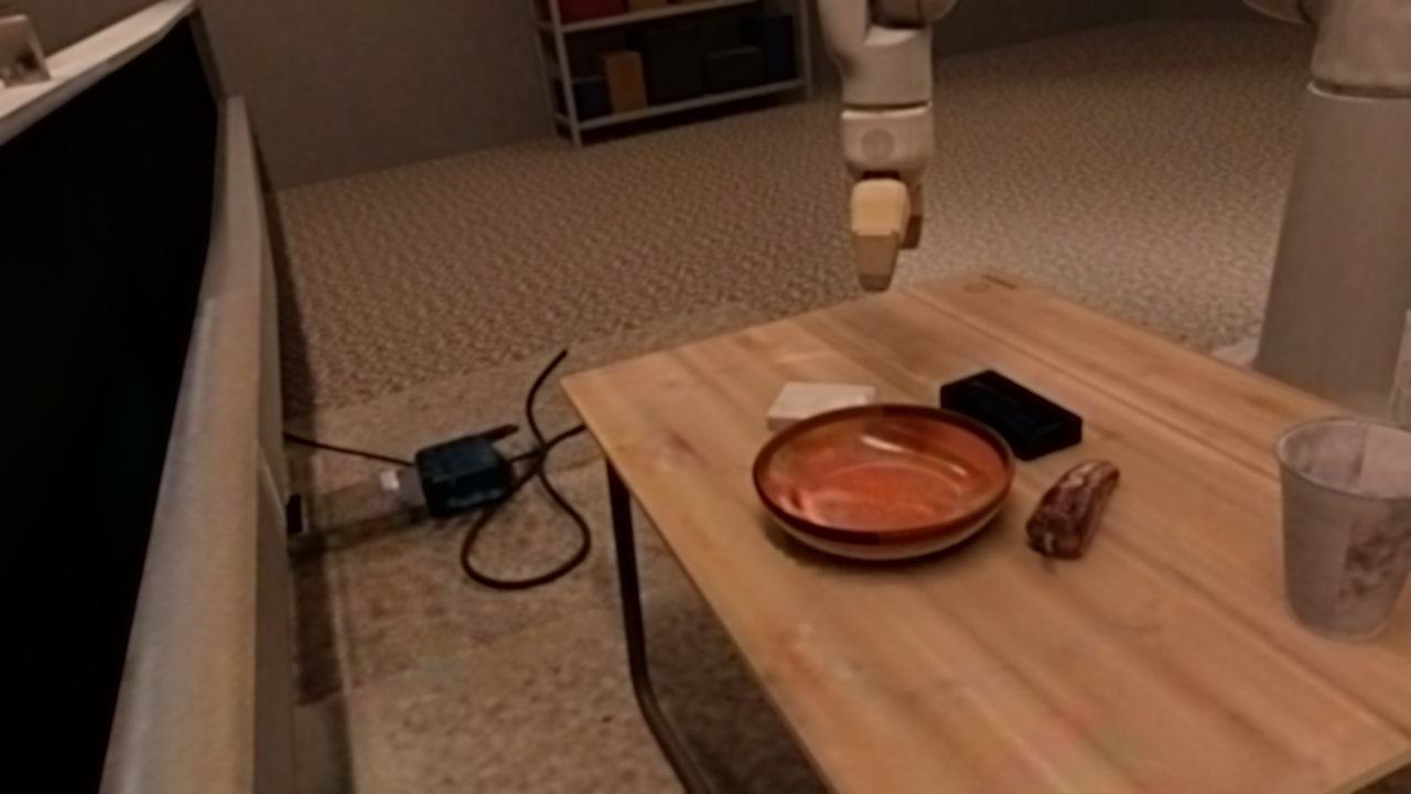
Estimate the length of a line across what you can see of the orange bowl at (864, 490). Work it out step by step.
Physical span ≈ 20.4 cm
Edges: (753, 480), (1013, 480)
Span in pixels = 1013 − 753 = 260 px
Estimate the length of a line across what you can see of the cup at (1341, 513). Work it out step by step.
Physical span ≈ 14.3 cm
Edges: (1341, 416), (1341, 640)
Span in pixels = 640 − 416 = 224 px
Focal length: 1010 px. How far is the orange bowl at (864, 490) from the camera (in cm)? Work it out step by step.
Distance = focal length × physical span ÷ span in pixels = 1010 × 20.4 ÷ 260 = 79.2 cm
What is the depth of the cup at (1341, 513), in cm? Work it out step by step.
Distance = focal length × physical span ÷ span in pixels = 1010 × 14.3 ÷ 224 = 64.5 cm
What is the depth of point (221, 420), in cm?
125.0
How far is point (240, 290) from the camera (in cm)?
174.4
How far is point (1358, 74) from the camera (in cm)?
105.1
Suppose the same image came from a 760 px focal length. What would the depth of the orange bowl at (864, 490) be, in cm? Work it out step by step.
Distance = focal length × physical span ÷ span in pixels = 760 × 20.4 ÷ 260 = 59.6 cm
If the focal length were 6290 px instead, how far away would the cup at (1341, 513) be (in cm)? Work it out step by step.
Distance = focal length × physical span ÷ span in pixels = 6290 × 14.3 ÷ 224 = 401.5 cm
